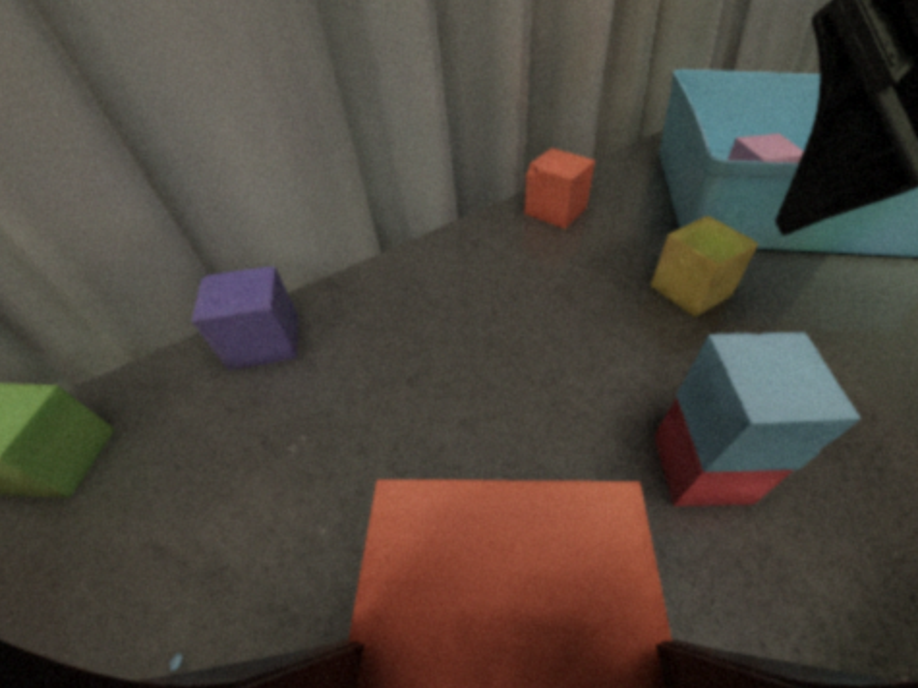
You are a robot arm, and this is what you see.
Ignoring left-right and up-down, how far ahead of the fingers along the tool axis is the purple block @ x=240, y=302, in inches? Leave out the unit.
11.4
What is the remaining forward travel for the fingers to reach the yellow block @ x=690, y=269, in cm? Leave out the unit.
35.6
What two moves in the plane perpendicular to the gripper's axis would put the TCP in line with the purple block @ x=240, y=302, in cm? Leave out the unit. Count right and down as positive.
(-21.5, -4.7)
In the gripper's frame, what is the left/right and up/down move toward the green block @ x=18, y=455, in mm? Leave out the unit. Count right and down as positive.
(-318, 39)
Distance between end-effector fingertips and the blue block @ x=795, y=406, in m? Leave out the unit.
0.208
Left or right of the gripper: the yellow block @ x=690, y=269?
right
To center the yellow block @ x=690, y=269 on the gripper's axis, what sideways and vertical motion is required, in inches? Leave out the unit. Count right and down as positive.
(7.2, -2.7)
